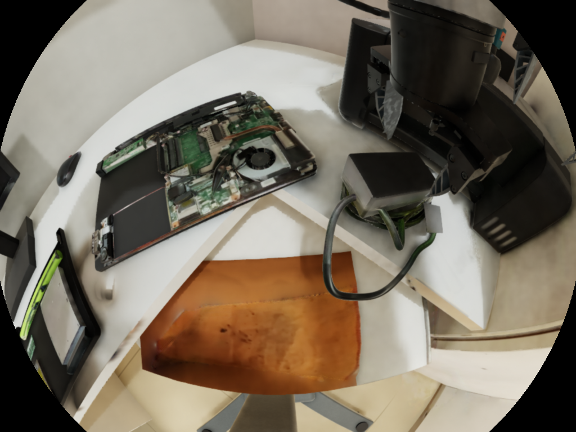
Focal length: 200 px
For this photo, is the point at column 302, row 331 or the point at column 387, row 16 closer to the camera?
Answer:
the point at column 387, row 16
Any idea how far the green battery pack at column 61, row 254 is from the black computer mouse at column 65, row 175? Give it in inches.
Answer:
8.0 in
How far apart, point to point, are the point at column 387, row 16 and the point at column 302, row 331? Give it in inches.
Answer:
14.2 in
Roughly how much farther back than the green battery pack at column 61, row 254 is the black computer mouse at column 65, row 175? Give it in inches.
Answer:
2.6 in
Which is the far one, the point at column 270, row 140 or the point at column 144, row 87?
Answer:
the point at column 144, row 87
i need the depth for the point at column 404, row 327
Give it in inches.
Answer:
9.8 in
